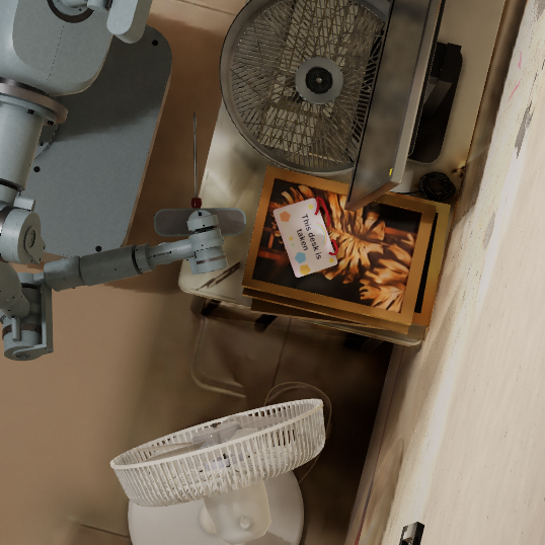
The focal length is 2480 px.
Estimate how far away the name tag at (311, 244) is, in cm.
447.8
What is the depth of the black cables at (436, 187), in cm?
452.2
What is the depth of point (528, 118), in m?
3.784
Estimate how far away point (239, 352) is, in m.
5.239
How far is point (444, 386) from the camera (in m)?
3.994
